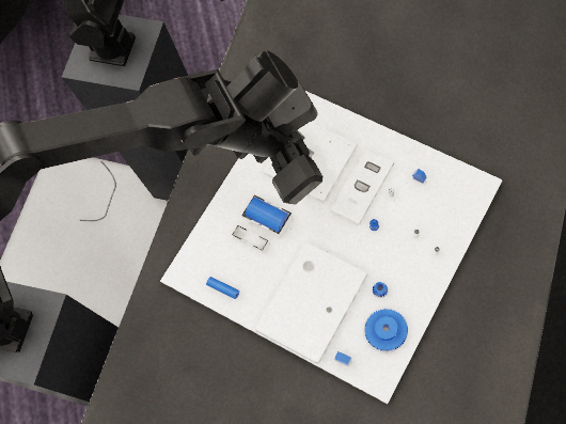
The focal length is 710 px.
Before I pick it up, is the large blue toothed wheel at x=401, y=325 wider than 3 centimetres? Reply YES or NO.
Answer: YES.
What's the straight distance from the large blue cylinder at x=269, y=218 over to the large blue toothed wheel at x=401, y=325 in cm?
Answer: Around 24.9 centimetres.
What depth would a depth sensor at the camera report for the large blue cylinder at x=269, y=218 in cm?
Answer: Around 104.8 centimetres.
